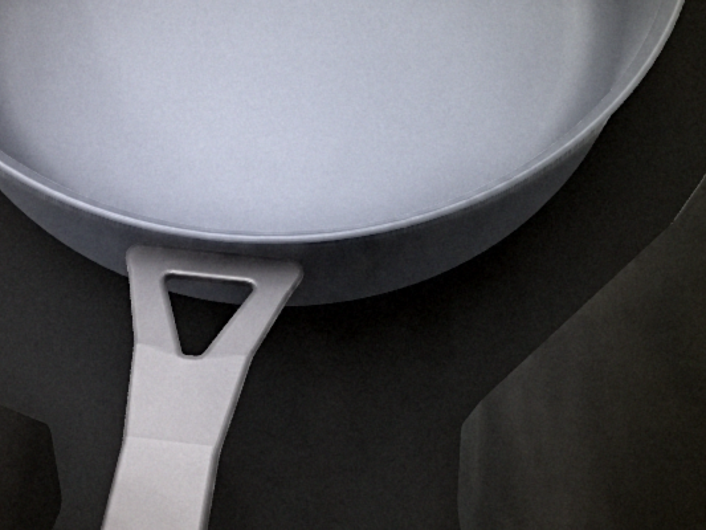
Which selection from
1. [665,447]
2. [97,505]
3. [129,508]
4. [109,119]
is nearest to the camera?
[665,447]

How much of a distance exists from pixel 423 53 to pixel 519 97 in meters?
0.02

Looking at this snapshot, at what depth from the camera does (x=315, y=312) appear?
0.15 meters

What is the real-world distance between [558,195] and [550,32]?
0.03m

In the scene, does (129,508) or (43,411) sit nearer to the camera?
(129,508)

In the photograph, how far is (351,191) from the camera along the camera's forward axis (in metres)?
0.15

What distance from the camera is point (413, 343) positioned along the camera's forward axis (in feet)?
0.48

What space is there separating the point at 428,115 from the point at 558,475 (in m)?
0.10

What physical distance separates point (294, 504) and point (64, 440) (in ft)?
0.11

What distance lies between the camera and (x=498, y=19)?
16.6cm

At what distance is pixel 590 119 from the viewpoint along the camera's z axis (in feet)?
0.39

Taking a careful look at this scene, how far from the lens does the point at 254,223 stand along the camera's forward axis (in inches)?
5.89

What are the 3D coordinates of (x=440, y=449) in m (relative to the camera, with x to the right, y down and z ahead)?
(0.013, 0.027, 0.139)

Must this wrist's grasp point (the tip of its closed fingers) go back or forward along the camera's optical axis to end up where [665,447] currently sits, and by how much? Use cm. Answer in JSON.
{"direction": "back", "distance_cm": 6.8}

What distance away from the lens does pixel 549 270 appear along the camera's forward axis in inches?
5.93

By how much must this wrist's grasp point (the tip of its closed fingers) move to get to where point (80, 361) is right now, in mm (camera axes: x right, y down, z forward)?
(-30, -9, 32)

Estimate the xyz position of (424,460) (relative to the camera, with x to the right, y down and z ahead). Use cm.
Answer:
(1.0, 2.8, 13.9)

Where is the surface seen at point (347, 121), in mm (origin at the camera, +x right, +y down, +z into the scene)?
(-1, -24, 157)

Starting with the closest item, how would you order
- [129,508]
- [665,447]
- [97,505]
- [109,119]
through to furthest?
[665,447]
[129,508]
[97,505]
[109,119]

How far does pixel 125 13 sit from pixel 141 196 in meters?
0.04

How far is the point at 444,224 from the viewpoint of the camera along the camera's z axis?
12.1 centimetres

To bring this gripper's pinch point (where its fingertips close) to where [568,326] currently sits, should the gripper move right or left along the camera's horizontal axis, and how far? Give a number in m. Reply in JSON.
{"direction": "right", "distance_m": 0.025}

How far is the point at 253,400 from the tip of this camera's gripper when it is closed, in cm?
3.0

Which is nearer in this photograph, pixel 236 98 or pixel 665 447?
pixel 665 447

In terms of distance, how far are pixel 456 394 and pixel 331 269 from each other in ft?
0.10

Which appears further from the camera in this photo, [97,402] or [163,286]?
[97,402]

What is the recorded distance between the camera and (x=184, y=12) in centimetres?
16.4
